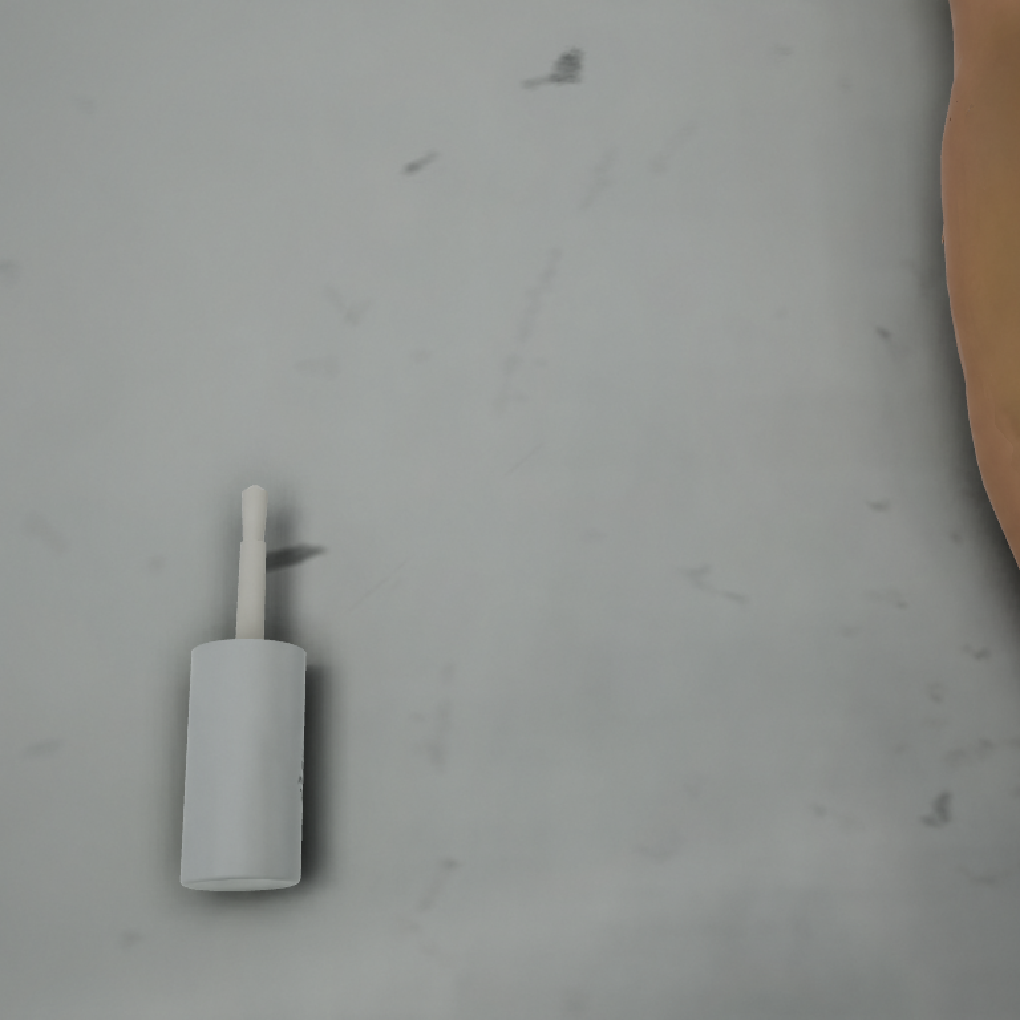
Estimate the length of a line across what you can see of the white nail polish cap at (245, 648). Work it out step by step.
Actual size ≈ 5.7 cm
Edges: (240, 890), (250, 486)
Size in the image = √((250 - 240)² + (890 - 486)²) = 404 px
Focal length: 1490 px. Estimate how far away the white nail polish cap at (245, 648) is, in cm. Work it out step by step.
Distance from the camera = focal length · actual size / size in the image = 1490 · 5.7 / 404 = 21.0 cm
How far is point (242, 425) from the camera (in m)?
0.23
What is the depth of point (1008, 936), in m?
0.20
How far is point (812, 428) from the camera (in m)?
0.22
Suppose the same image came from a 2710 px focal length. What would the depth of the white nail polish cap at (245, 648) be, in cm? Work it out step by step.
Distance from the camera = focal length · actual size / size in the image = 2710 · 5.7 / 404 = 38.2 cm
